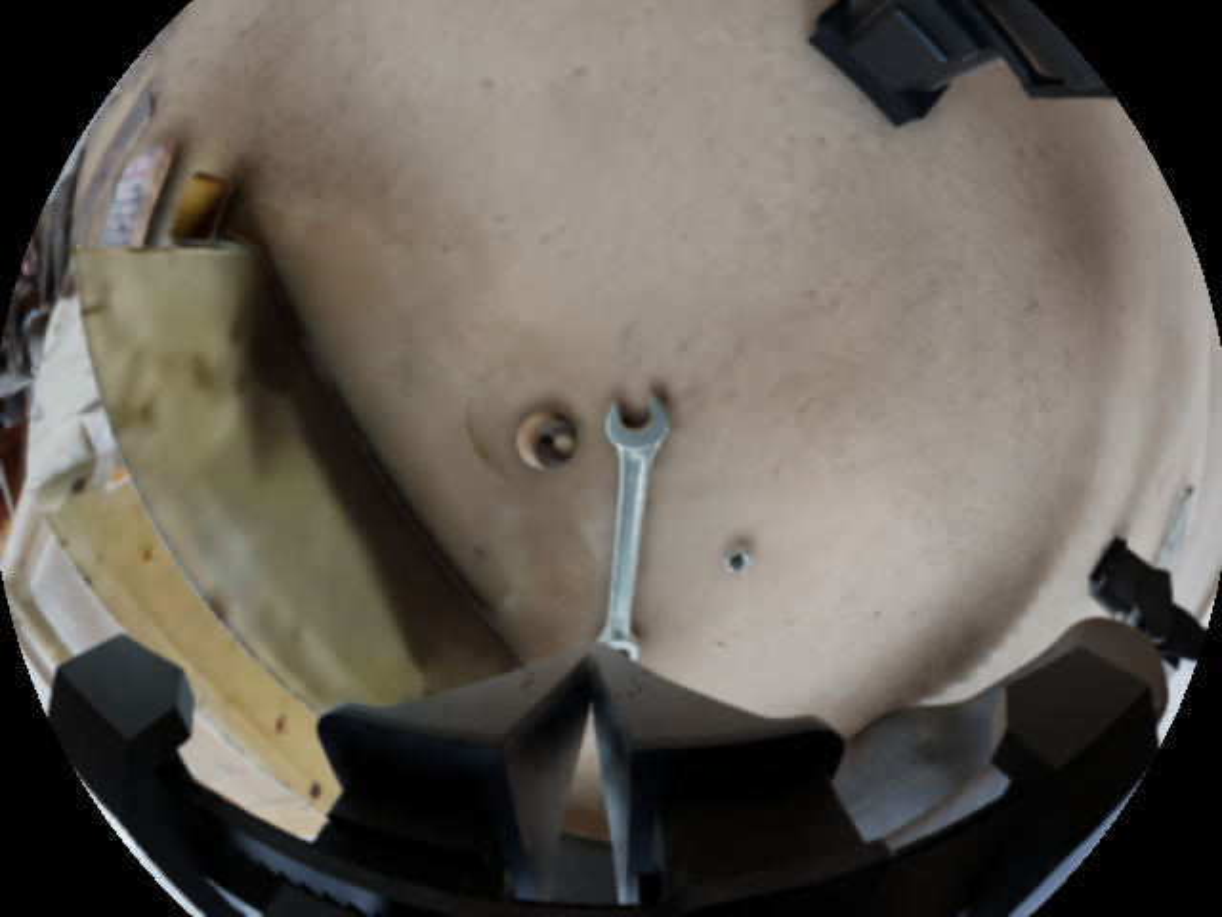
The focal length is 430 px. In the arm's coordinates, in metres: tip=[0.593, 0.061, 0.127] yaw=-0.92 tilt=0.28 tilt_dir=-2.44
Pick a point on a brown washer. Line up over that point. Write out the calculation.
Brown washer: at (527, 434)
Spot straight below the gripper: (597, 506)
Gap right in the picture ≈ -0.029 m
Gap up in the picture ≈ 0.037 m
Picture right, in the arm's axes = (cos(yaw), sin(yaw)) = (cos(-0.92), sin(-0.92)) = (0.606, -0.796)
Picture up, in the arm's axes = (-sin(yaw), cos(yaw)) = (0.796, 0.606)
Move = gap right * picture right + gap up * picture up = -0.029 * (0.606, -0.796) + 0.037 * (0.796, 0.606) = (0.012, 0.046) m
Goal = tip + move = (0.593, 0.061) + (0.012, 0.046) = (0.605, 0.107) m
Length of the move = sqrt(0.012^2 + 0.046^2) = 0.048 m
Already lined up (within 0.02 m)? 0.048 >= 0.02, so no
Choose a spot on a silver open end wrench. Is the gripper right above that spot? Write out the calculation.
Silver open end wrench: at (629, 514)
Spot straight below the gripper: (597, 506)
Gap right in the picture ≈ 0.015 m
Gap up in the picture ≈ -0.002 m
Picture right, in the arm's axes = (cos(yaw), sin(yaw)) = (cos(-0.92), sin(-0.92)) = (0.606, -0.796)
Picture up, in the arm's axes = (-sin(yaw), cos(yaw)) = (0.796, 0.606)
Move = gap right * picture right + gap up * picture up = 0.015 * (0.606, -0.796) + (-0.002) * (0.796, 0.606) = (0.007, -0.013) m
Goal = tip + move = (0.593, 0.061) + (0.007, -0.013) = (0.600, 0.048) m
Length of the move = sqrt(0.007^2 + (-0.013)^2) = 0.015 m
Lined up (within 0.02 m)? 0.015 < 0.02, so yes
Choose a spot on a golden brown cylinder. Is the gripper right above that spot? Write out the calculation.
Golden brown cylinder: at (197, 209)
Spot straight below the gripper: (597, 506)
Gap right in the picture ≈ -0.195 m
Gap up in the picture ≈ 0.166 m
Picture right, in the arm's axes = (cos(yaw), sin(yaw)) = (cos(-0.92), sin(-0.92)) = (0.606, -0.796)
Picture up, in the arm's axes = (-sin(yaw), cos(yaw)) = (0.796, 0.606)
Move = gap right * picture right + gap up * picture up = -0.195 * (0.606, -0.796) + 0.166 * (0.796, 0.606) = (0.014, 0.256) m
Goal = tip + move = (0.593, 0.061) + (0.014, 0.256) = (0.607, 0.317) m
Length of the move = sqrt(0.014^2 + 0.256^2) = 0.256 m
Lined up (within 0.02 m)? 0.256 >= 0.02, so no
